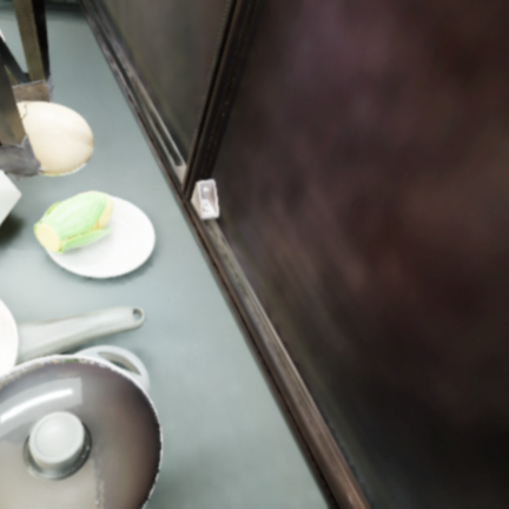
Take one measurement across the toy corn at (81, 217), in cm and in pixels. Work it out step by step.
Physical span ≈ 3.2 cm
Opposite edges: (65, 200), (90, 227)
Span in pixels = √((90 - 65)² + (227 - 200)²) = 37 px
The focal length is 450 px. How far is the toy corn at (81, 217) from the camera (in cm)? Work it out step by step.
Distance from the camera = focal length × physical span / span in pixels = 450 × 3.2 / 37 = 38.9 cm
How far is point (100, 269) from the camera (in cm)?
39.9
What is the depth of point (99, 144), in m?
0.509
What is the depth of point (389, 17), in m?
0.241
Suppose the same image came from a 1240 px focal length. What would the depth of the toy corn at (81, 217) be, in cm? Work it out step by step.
Distance from the camera = focal length × physical span / span in pixels = 1240 × 3.2 / 37 = 107.2 cm
